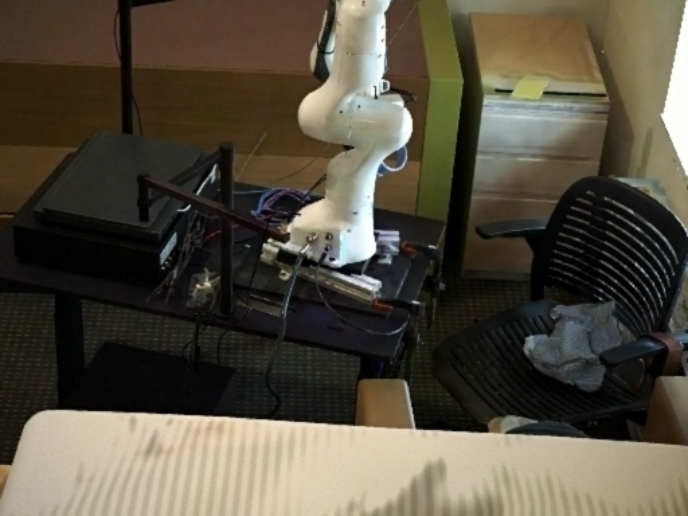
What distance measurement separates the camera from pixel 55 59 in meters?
4.16

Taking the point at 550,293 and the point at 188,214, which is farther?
the point at 550,293

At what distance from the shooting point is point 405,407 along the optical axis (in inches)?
125.02

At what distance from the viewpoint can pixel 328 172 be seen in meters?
3.34

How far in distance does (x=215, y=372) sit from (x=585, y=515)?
6.273 ft

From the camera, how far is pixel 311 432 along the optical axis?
2.31 m

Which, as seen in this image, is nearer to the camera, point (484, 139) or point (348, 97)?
point (348, 97)

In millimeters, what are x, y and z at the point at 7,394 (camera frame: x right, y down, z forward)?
(-942, 382, 4140)

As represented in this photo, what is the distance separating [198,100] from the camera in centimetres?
421.2

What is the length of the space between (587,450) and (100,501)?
755 millimetres

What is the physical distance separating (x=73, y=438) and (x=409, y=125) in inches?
49.75

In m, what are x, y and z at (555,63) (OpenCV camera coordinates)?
(0.661, -0.606, 4.618)

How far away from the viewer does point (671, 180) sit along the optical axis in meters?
4.10

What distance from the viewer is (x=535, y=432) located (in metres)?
3.29

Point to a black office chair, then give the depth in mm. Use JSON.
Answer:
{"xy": [480, 405], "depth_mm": 3539}

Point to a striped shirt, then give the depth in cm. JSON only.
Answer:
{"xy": [561, 356], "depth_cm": 364.1}

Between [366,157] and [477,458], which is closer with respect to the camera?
[477,458]

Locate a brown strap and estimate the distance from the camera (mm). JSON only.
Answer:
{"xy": [677, 352], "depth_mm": 3386}

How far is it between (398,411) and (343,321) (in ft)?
0.93

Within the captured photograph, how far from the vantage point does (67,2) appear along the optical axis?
448.7 centimetres
